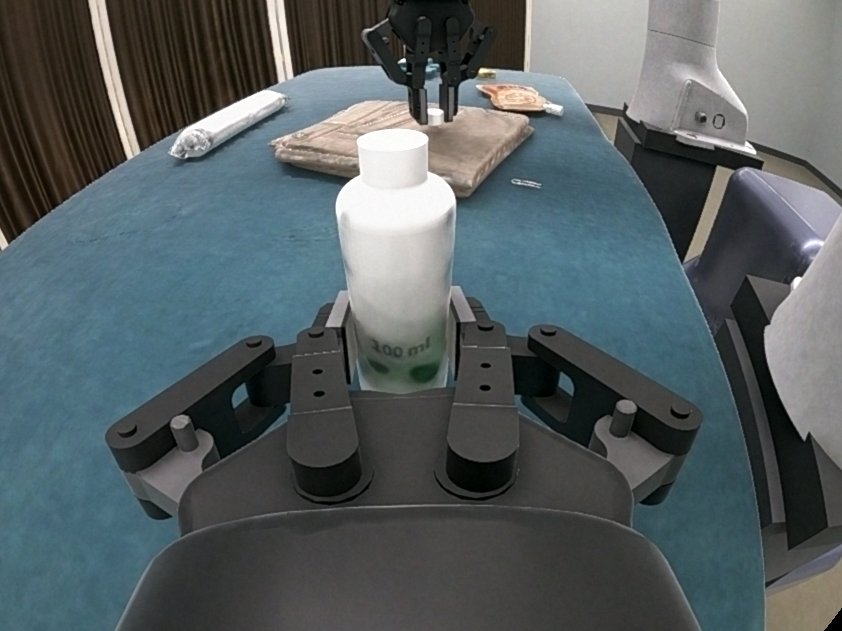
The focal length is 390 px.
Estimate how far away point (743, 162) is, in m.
0.37
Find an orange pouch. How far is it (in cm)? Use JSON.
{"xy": [513, 93], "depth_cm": 56.4}
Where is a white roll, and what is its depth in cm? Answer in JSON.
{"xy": [263, 102], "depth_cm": 56.1}
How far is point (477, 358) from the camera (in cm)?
8.8
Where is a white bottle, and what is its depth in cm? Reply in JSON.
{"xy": [401, 248], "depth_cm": 10.8}
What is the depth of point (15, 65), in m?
0.53
